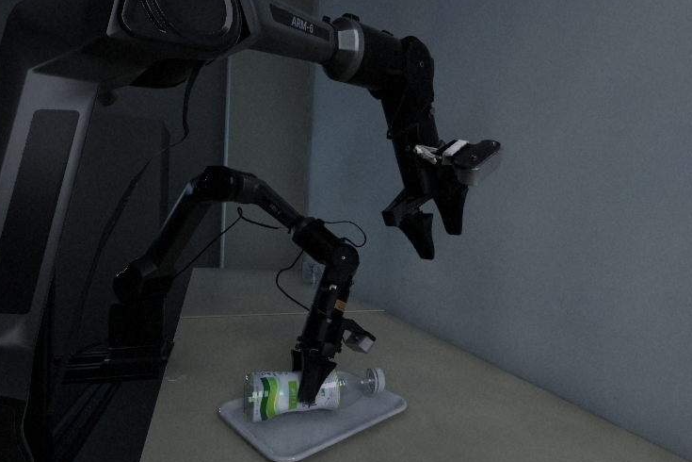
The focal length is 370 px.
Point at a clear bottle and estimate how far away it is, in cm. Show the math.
Location: (344, 381)
Endpoints: (241, 398), (378, 382)
Apparent span = √((378 - 241)² + (398 - 382)²) = 138 px
Physical span ≈ 21.8 cm
Depth = focal length · physical span / apparent span = 370 · 21.8 / 138 = 58.4 cm
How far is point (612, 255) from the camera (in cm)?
63.0
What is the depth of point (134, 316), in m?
0.727
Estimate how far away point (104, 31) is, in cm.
19.9
